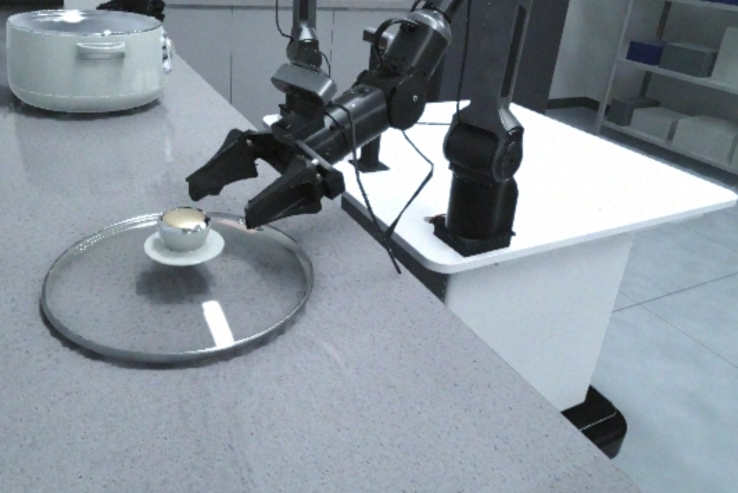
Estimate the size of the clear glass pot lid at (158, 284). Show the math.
Actual size ≈ 22.8 cm
Edge pixels: (41, 284), (313, 284)
Size in the image = 313 − 41 = 272 px
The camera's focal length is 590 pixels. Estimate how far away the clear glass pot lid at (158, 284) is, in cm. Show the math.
Depth = focal length × actual size / size in the image = 590 × 22.8 / 272 = 49.5 cm
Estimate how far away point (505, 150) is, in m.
0.758
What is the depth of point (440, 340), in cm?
48.8
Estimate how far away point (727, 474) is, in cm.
145.9
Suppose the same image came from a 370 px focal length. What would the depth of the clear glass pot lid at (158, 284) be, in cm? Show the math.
Depth = focal length × actual size / size in the image = 370 × 22.8 / 272 = 31.0 cm
